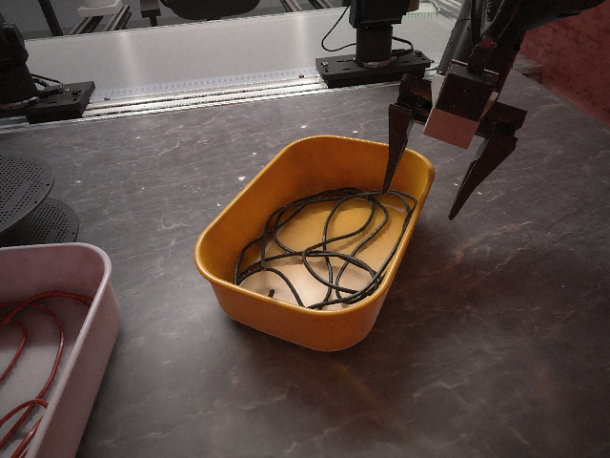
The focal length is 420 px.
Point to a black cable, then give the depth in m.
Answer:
(319, 305), 0.343 m

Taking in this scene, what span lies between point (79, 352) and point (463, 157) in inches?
19.02

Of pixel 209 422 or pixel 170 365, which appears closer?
pixel 209 422

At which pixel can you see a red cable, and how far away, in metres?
[55, 293], 0.372 metres

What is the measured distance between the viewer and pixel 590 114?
27.43 inches

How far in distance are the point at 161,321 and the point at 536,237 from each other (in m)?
0.373

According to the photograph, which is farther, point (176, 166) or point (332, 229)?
point (176, 166)

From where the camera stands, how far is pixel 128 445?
0.961ft

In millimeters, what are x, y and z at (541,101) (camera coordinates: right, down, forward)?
(374, -201, 672)

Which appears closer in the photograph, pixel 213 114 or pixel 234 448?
pixel 234 448

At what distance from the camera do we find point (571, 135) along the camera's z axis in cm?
58.6

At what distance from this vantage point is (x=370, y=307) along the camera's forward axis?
30.8 centimetres

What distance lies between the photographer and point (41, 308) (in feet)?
1.243

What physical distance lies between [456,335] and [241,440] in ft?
0.607

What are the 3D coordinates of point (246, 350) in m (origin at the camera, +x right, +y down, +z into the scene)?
(-0.048, 0.099, 0.346)

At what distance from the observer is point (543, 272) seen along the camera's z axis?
0.395m

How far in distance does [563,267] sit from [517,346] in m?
0.113

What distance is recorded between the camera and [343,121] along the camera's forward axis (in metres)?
0.655

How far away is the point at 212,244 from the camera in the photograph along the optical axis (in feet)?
1.207
